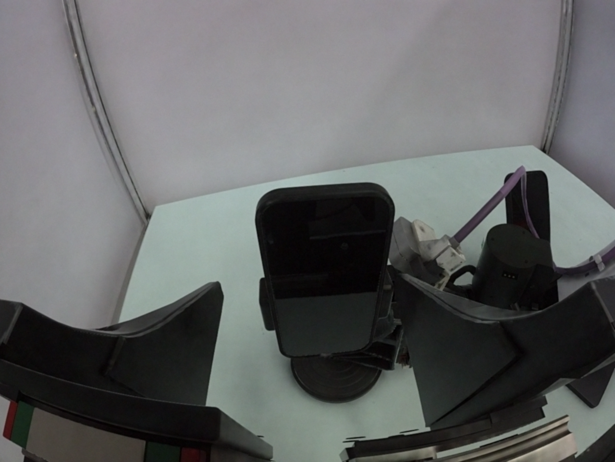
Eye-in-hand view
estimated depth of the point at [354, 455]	61mm
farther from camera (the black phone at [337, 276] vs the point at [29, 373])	the black phone at [337, 276]
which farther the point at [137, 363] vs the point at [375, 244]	the point at [375, 244]
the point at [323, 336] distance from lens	225mm
